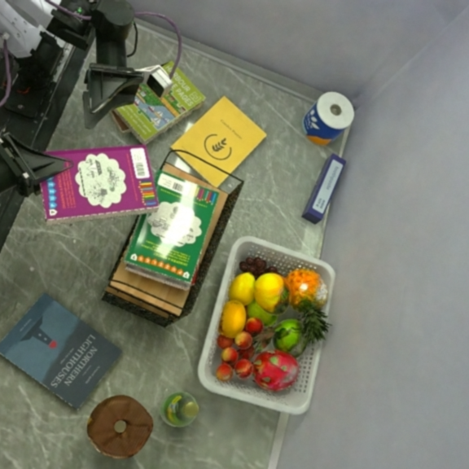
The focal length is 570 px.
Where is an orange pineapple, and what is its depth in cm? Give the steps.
Position in the image: (302, 293)
Opposite edges: (303, 268), (315, 340)
Size in the image = sqrt((315 - 303)^2 + (340 - 268)^2) = 73 px
Real size: about 16.7 cm
Depth = focal length * real size / size in the image = 570 * 16.7 / 73 = 130.4 cm
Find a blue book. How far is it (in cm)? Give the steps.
Position in the image: (72, 352)
Opposite edges: (19, 320), (99, 381)
Size in the image = sqrt((99 - 19)^2 + (381 - 320)^2) = 101 px
Real size: about 20.6 cm
Depth = focal length * real size / size in the image = 570 * 20.6 / 101 = 116.3 cm
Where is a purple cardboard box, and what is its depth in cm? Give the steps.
Position in the image: (333, 175)
Opposite edges: (310, 221), (338, 156)
Size in the image = sqrt((338 - 310)^2 + (221 - 156)^2) = 71 px
Real size: about 19.4 cm
Depth = focal length * real size / size in the image = 570 * 19.4 / 71 = 155.7 cm
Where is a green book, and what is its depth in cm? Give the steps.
Position in the image: (174, 229)
Opposite edges: (156, 273), (189, 181)
Size in the image = sqrt((189 - 156)^2 + (273 - 181)^2) = 98 px
Real size: about 20.0 cm
Depth = focal length * real size / size in the image = 570 * 20.0 / 98 = 116.3 cm
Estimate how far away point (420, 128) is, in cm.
118.3
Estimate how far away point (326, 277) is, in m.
1.351
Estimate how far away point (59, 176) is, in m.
1.019
